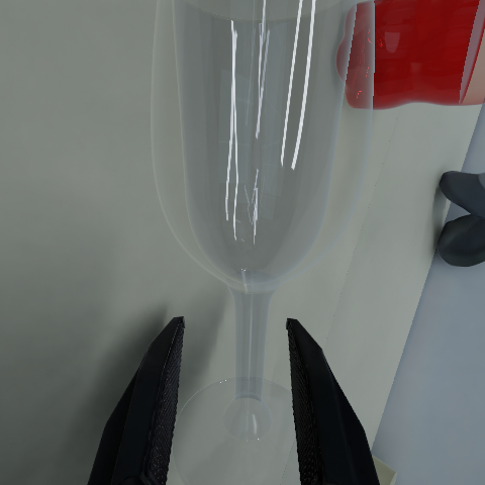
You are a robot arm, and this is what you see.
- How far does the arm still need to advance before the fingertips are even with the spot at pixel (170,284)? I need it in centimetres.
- 1.9 centimetres
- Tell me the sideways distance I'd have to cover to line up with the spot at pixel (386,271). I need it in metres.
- 0.189 metres right
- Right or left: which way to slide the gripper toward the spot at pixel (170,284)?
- left
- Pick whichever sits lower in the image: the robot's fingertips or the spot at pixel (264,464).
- the spot at pixel (264,464)
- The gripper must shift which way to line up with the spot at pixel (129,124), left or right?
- left
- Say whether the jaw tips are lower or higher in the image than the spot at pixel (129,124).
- lower
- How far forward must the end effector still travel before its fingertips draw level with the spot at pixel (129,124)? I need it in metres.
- 0.036 metres
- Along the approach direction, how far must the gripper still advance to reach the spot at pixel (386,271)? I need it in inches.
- 7.4 inches
